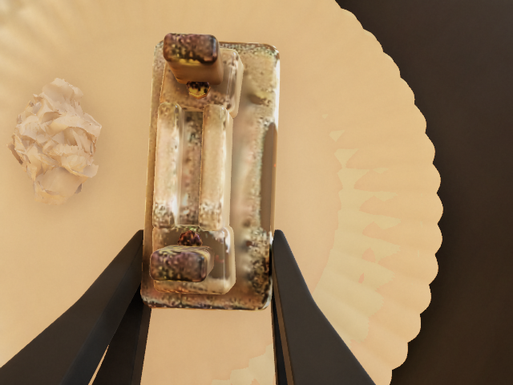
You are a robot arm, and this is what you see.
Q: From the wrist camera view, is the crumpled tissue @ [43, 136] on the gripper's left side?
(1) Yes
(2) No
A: 1
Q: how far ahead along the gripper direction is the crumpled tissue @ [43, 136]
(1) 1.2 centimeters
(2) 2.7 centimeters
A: 2
